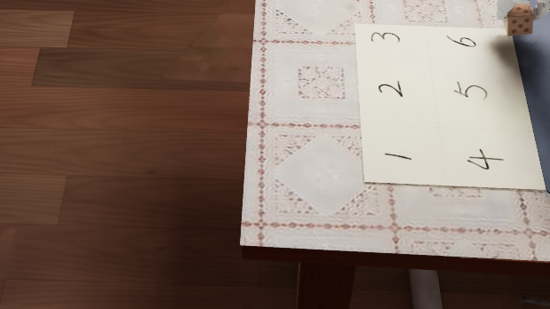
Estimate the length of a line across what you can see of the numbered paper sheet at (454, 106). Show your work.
Real size ≈ 19.0 cm
Endpoints: (359, 103), (528, 109)
Size in pixels = √((528 − 359)² + (109 − 103)²) = 169 px
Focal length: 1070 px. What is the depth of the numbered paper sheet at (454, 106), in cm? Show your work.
Distance = focal length × real size ÷ size in pixels = 1070 × 19.0 ÷ 169 = 120.3 cm
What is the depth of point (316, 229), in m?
1.084
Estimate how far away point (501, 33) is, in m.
1.305
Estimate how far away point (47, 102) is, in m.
2.296
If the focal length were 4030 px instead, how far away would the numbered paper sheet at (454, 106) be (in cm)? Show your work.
Distance = focal length × real size ÷ size in pixels = 4030 × 19.0 ÷ 169 = 453.1 cm
